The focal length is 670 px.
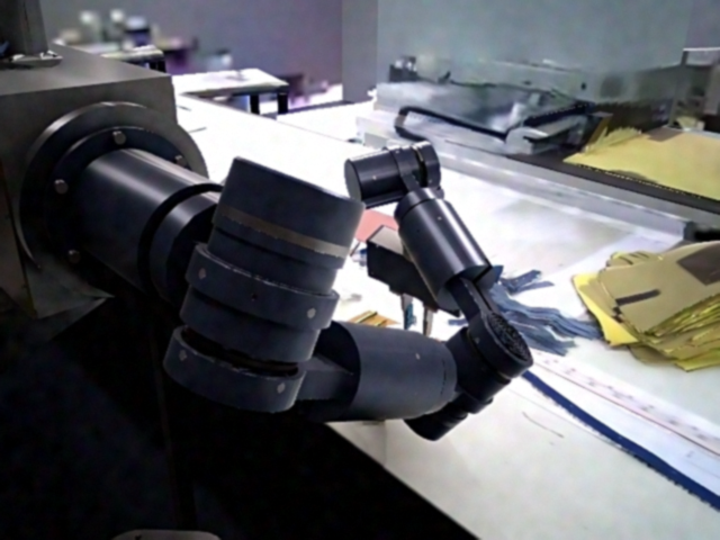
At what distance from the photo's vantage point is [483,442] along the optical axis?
98.4 cm

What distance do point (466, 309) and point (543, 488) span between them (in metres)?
0.359

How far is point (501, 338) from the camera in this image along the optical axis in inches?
25.71

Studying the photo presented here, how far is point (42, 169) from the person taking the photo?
53.6cm

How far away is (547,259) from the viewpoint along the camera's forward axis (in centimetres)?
157.1

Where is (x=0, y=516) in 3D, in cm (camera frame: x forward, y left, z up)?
(185.7, 99.9, -68.6)

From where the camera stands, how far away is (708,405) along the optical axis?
107.1cm

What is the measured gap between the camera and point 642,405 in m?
1.066

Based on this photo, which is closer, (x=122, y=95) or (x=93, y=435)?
(x=122, y=95)

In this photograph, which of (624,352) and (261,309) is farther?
(624,352)

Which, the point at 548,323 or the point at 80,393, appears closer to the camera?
the point at 548,323

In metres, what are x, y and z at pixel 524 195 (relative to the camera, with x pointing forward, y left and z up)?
(1.981, -0.488, 0.222)

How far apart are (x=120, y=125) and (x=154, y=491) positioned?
5.351ft

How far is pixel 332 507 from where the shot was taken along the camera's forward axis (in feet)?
6.233

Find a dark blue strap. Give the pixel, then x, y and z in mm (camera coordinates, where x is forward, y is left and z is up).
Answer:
[545, 388], at (1100, -305, -195)

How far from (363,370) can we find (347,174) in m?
0.384

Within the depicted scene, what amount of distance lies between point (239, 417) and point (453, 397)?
5.629 ft

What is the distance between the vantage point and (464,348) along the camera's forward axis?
0.664m

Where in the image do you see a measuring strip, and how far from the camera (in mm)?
(705,442), 987 mm
